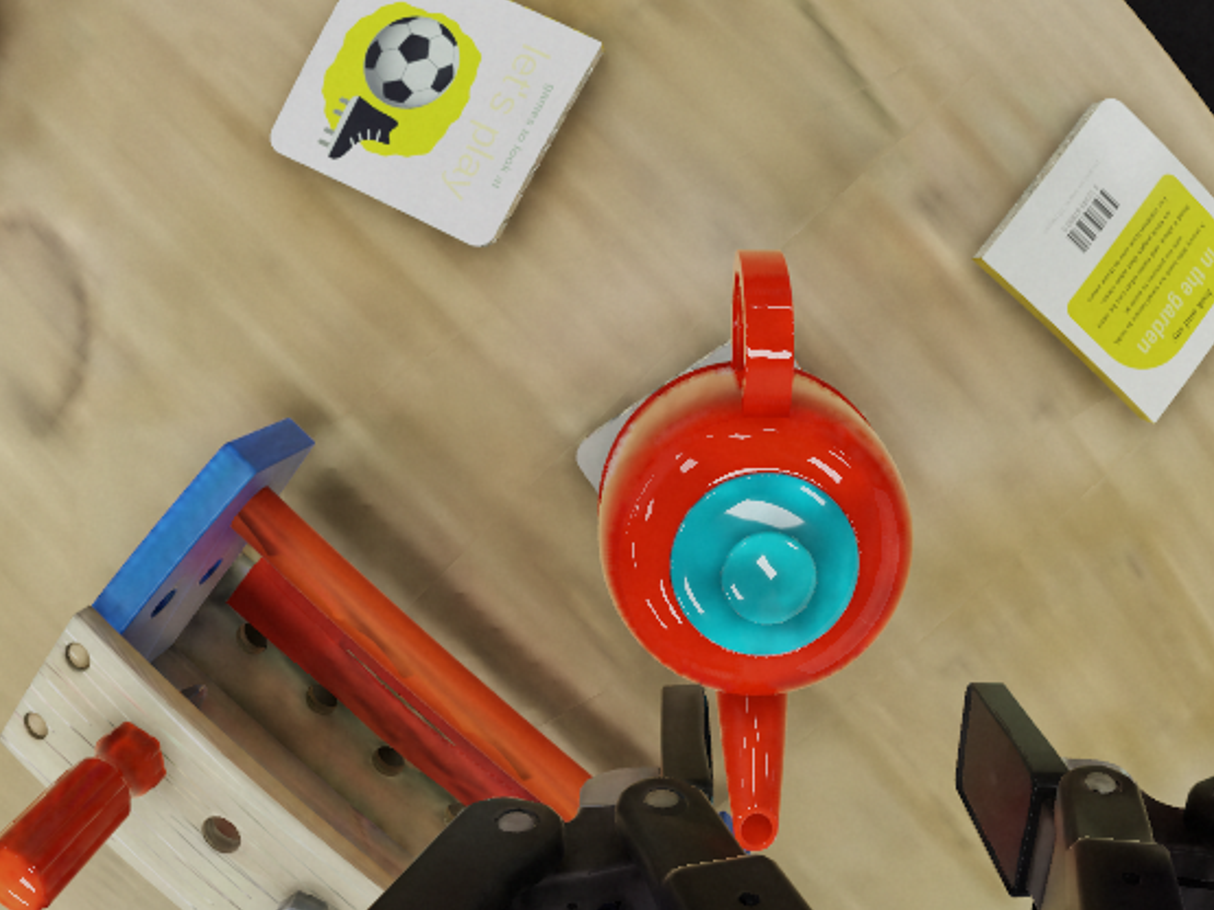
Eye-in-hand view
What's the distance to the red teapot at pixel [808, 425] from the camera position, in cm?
The red teapot at pixel [808, 425] sits about 27.6 cm away.

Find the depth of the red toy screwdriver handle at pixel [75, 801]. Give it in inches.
It's 9.5 in away.

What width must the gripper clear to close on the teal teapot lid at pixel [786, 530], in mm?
I'd put it at 56 mm.

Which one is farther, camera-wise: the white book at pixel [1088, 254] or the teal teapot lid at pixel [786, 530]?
The white book is deeper.

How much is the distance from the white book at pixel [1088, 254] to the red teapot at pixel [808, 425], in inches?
My estimate is 6.2 in.

